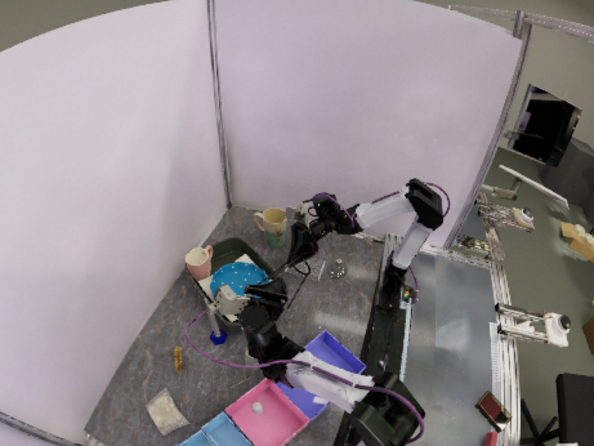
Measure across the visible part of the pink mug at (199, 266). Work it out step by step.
Real size ≈ 11.7 cm
Edge pixels: (199, 247), (199, 280)
Size in pixels = 280 − 247 = 33 px
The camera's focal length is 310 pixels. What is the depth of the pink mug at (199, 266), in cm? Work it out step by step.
Depth = focal length × real size / size in pixels = 310 × 11.7 / 33 = 109.9 cm
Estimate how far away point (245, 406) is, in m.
0.804
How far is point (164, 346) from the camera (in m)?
0.931
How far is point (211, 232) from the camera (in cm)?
128.2
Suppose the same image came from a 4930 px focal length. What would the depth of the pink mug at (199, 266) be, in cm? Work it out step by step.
Depth = focal length × real size / size in pixels = 4930 × 11.7 / 33 = 1747.9 cm
